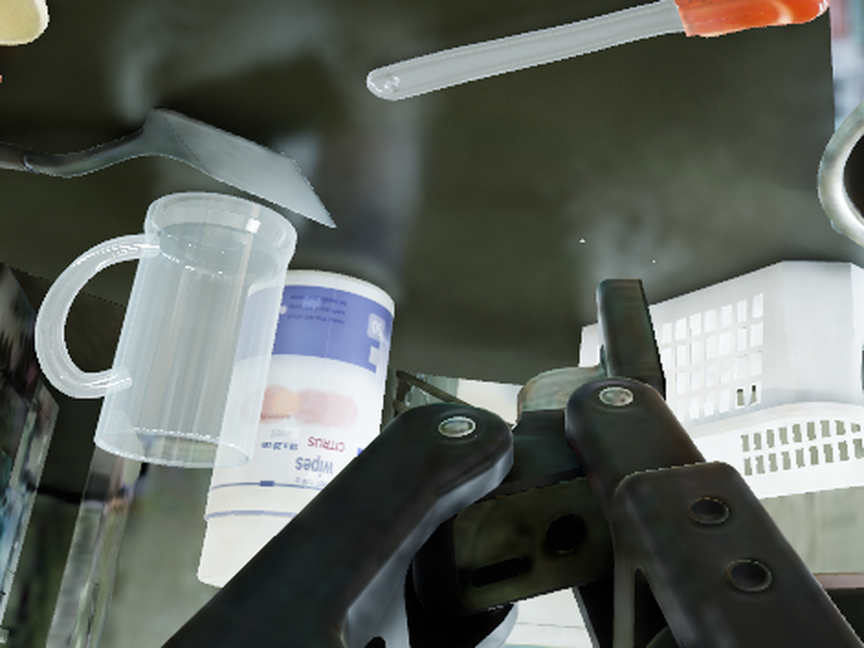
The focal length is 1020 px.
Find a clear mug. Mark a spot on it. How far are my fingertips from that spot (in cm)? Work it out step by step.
Where the fingertips would meet: pixel (753, 332), depth ≈ 16.8 cm
Clear mug: pixel (182, 379), depth ≈ 58.2 cm
Forward = object depth − fingertip depth = 58.2 − 16.8 = 41.4 cm
Right of the fingertips ≈ -25.4 cm
Down from the fingertips ≈ 7.4 cm
Straight-line distance = √(forward² + right² + down²) = √(41.4² + (-25.4)² + 7.4²) = 49.1 cm
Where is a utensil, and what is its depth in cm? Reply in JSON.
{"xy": [707, 2], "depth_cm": 43.2}
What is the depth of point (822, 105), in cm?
51.7
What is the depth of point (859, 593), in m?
0.091
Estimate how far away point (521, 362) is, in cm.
91.4
